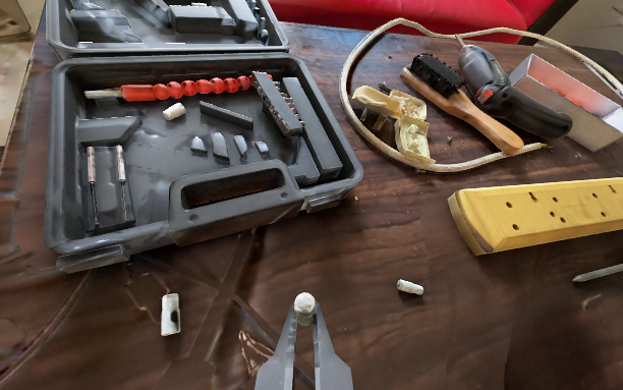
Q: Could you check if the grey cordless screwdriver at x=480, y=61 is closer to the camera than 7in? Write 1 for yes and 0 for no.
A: 0
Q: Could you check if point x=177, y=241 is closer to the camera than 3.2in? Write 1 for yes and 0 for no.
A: 0
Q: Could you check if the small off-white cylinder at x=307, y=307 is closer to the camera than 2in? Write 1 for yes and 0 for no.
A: 0
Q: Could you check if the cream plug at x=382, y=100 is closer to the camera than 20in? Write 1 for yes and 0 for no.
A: 1
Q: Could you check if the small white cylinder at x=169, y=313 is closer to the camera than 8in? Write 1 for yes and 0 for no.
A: 1
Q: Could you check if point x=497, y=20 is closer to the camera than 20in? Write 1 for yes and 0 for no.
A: 0
